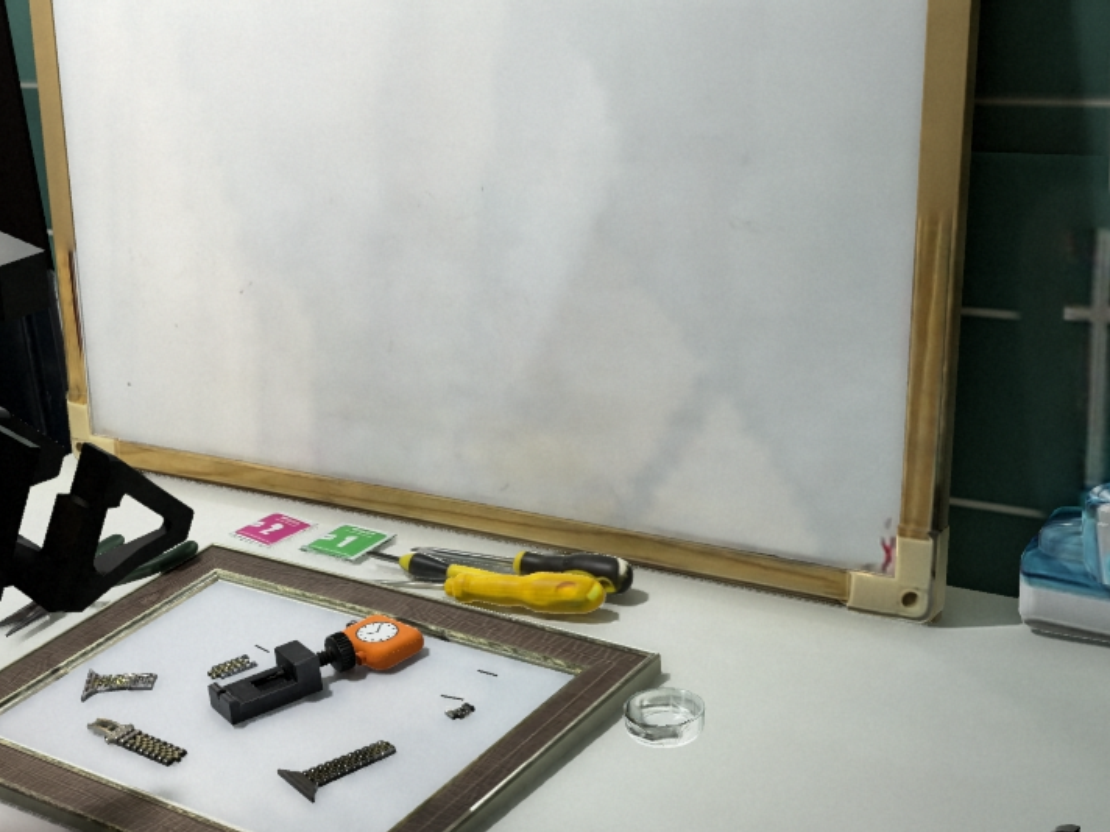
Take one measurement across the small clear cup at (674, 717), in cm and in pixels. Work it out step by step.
True span ≈ 3.7 cm
Edges: (623, 717), (704, 717)
Span in pixels = 704 - 623 = 81 px
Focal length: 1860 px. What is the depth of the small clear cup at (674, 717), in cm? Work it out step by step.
Depth = focal length · true span / span in pixels = 1860 · 3.7 / 81 = 85.0 cm
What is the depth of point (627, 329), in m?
1.009
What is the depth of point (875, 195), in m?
0.900
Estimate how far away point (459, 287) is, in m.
1.072
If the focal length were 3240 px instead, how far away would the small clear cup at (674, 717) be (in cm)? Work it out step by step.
Depth = focal length · true span / span in pixels = 3240 · 3.7 / 81 = 148.0 cm
